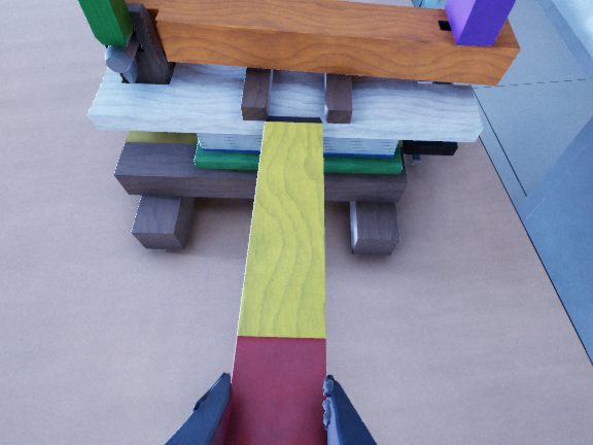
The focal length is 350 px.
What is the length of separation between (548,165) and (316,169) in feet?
4.447

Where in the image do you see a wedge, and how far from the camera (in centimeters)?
(268, 310), 10.7 centimeters

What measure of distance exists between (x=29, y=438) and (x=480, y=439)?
217 millimetres

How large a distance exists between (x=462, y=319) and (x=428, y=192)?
0.086 m

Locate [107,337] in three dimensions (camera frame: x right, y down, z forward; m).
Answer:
(-0.102, 0.062, 0.194)

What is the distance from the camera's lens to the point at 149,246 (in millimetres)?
214

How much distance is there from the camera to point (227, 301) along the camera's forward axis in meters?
0.203

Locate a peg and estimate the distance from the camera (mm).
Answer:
(118, 61), 148 mm

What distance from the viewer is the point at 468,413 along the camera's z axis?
175mm

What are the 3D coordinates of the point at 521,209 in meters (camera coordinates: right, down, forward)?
(0.454, -0.026, 0.700)

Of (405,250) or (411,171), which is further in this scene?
(411,171)

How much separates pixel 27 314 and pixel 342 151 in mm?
196

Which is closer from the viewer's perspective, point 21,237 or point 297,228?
point 297,228

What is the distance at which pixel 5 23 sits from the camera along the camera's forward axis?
327 millimetres

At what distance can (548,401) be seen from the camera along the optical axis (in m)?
0.177

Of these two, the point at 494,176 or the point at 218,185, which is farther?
the point at 494,176

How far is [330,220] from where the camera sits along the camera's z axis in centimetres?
22.8

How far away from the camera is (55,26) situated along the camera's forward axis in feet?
1.065

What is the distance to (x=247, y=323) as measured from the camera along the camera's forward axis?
0.105m
